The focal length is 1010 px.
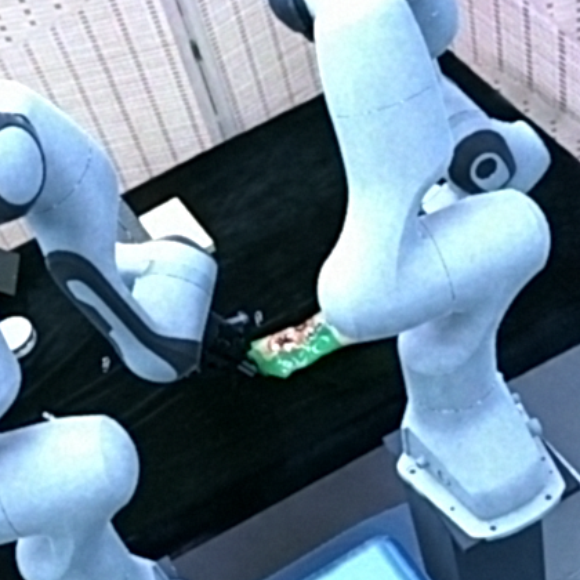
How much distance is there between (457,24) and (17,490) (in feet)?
2.376

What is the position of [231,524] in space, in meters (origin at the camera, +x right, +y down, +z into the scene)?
(-0.083, 0.332, 1.415)

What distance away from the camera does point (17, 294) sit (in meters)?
1.763

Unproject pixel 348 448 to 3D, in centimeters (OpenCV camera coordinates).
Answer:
(8.3, 22.6, 143.8)

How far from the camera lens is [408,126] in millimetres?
1002

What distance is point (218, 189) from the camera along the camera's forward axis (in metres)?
1.835

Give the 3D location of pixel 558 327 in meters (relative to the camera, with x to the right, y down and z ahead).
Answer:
(0.389, 0.057, 1.487)

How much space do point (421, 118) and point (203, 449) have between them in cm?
63.8

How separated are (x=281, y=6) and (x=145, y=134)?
110.6cm

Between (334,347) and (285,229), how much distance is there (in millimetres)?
314

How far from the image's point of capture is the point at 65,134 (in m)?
1.022

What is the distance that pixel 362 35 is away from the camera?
0.975m

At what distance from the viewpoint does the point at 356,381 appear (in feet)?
4.800

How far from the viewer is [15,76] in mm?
2054

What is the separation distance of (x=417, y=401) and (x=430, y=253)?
24.3 cm

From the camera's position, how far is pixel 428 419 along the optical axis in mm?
1235

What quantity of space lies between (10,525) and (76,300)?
0.879 feet

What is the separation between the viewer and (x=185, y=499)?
1386mm
